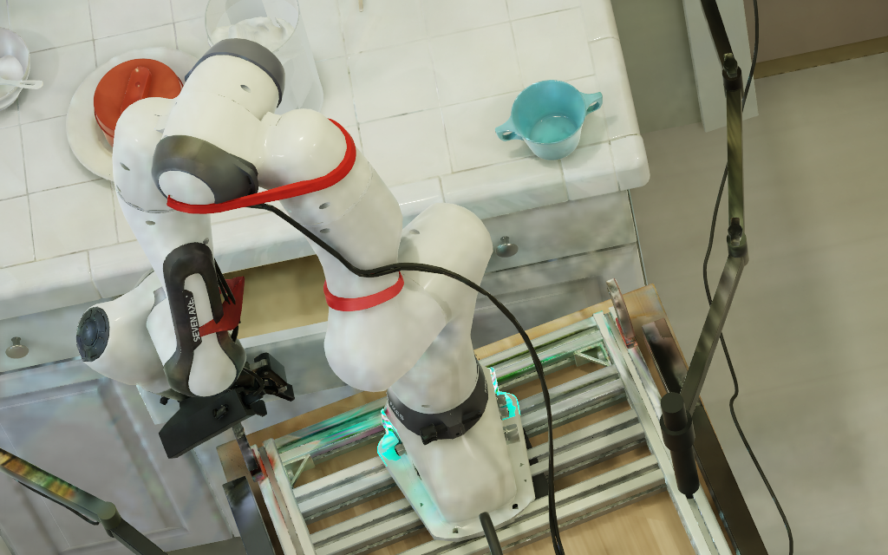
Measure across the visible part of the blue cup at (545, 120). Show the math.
True size ≈ 9.8 cm
Opposite edges: (529, 147), (568, 83)
Apparent size = √((568 − 529)² + (147 − 83)²) = 75 px
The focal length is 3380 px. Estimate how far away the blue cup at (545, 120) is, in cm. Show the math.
Depth = focal length × true size ÷ apparent size = 3380 × 9.8 ÷ 75 = 441.7 cm
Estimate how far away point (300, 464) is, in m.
4.315
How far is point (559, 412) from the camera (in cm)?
428.2
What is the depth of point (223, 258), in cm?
439.5
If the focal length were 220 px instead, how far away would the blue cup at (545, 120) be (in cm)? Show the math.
Depth = focal length × true size ÷ apparent size = 220 × 9.8 ÷ 75 = 28.7 cm
